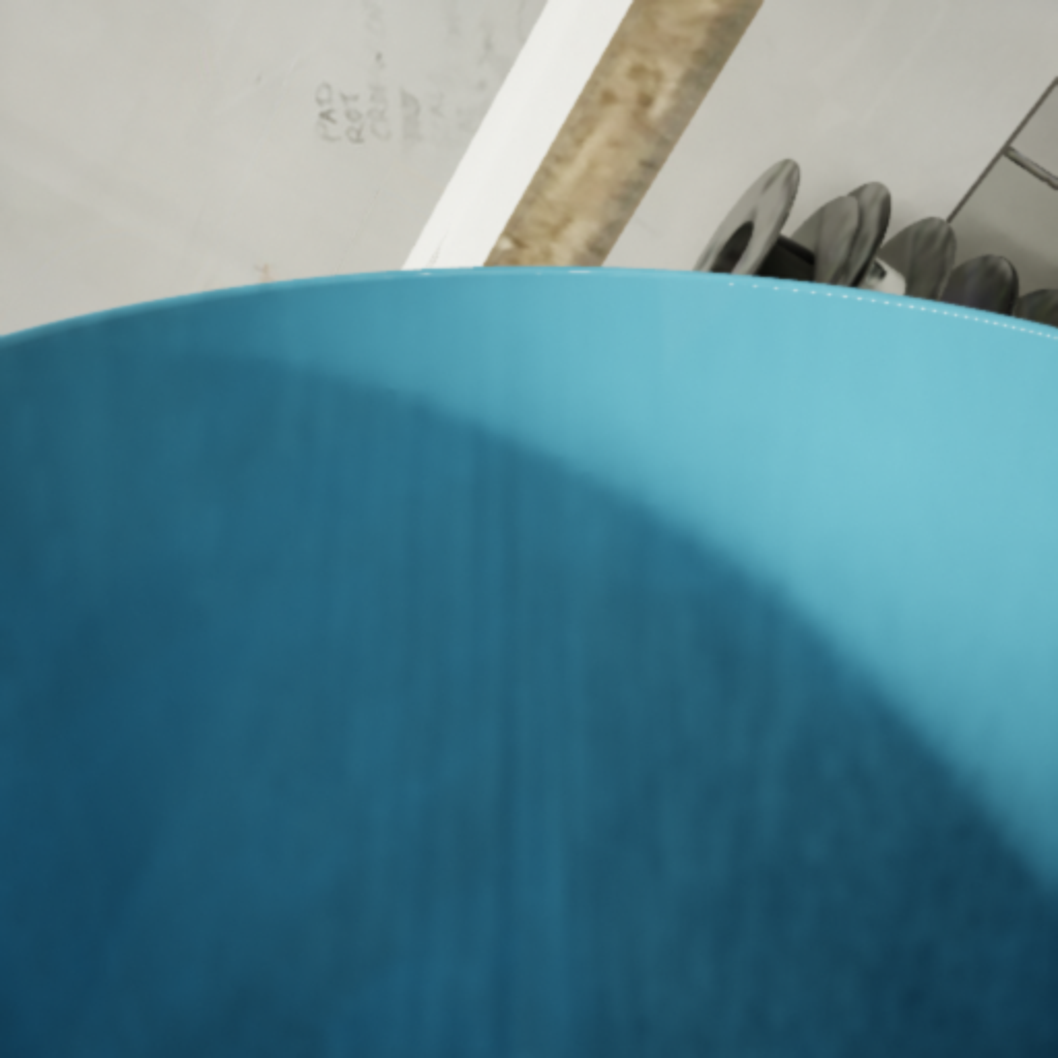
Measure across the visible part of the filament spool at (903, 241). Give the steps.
True size ≈ 7.9 cm
Endpoints: (857, 234), (952, 249)
Apparent size = √((952 - 857)² + (249 - 234)²) = 96 px
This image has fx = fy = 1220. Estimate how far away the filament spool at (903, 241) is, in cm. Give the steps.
Distance from the camera = focal length · true size / apparent size = 1220 · 7.9 / 96 = 100.4 cm
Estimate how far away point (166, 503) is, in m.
0.083
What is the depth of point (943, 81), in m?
1.193
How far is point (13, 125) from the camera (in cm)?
125.4
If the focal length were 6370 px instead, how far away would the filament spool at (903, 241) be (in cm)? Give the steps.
Distance from the camera = focal length · true size / apparent size = 6370 · 7.9 / 96 = 524.2 cm
